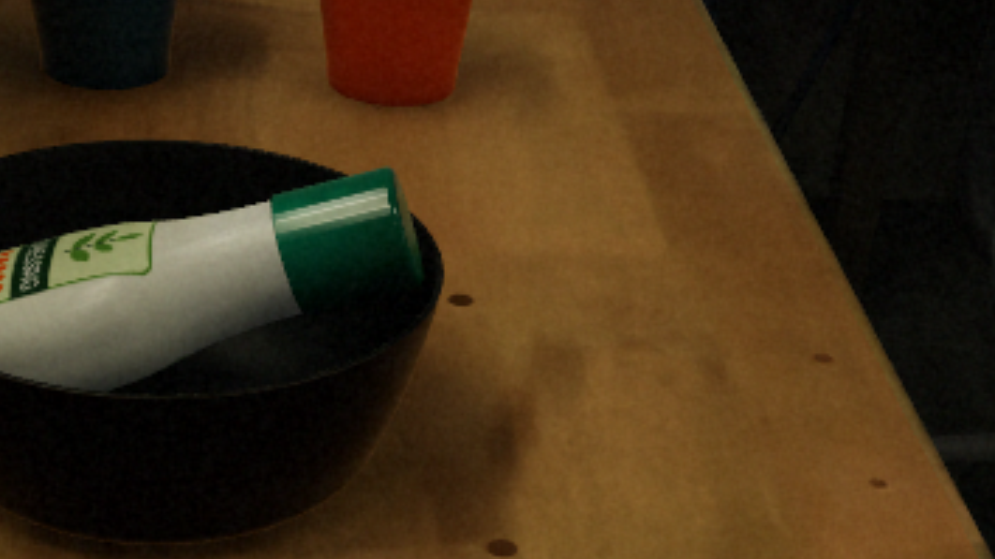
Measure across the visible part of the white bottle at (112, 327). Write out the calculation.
True size ~ 5.0 cm
Edges: (87, 230), (128, 384)
Apparent size = sqrt((128 - 87)**2 + (384 - 230)**2) = 159 px
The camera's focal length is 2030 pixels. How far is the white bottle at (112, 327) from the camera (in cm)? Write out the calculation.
Depth = focal length * true size / apparent size = 2030 * 5.0 / 159 = 63.8 cm
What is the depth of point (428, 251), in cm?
62.9
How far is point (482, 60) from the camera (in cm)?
94.8
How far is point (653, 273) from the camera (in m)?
0.775
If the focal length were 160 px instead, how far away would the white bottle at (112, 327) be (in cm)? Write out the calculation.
Depth = focal length * true size / apparent size = 160 * 5.0 / 159 = 5.0 cm
